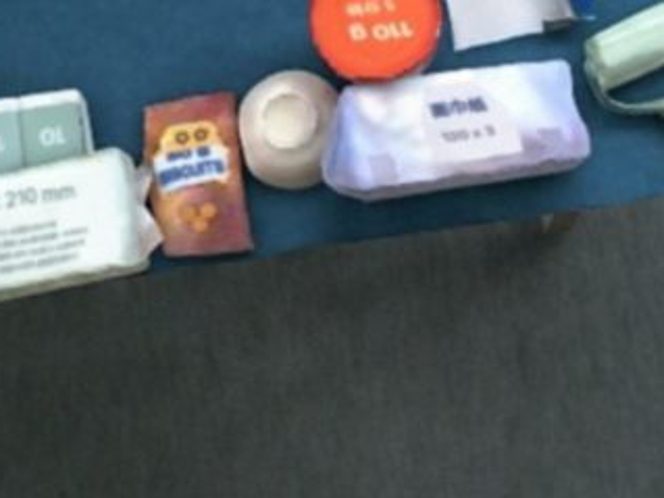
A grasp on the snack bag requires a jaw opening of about 0.3 ft.
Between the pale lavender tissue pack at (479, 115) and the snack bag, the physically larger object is the pale lavender tissue pack.
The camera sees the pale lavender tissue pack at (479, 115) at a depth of 4.4 ft.
